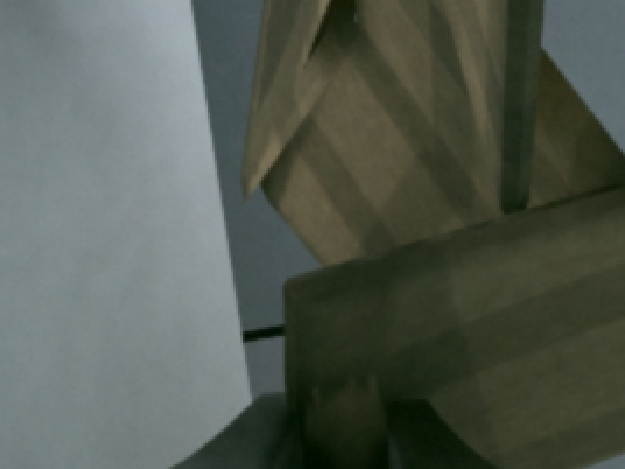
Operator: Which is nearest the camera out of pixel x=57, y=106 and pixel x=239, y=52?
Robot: pixel x=57, y=106
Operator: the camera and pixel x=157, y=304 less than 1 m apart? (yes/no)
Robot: yes
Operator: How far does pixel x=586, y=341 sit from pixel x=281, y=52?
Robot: 0.14 m
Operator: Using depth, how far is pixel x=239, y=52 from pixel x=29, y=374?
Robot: 0.30 m
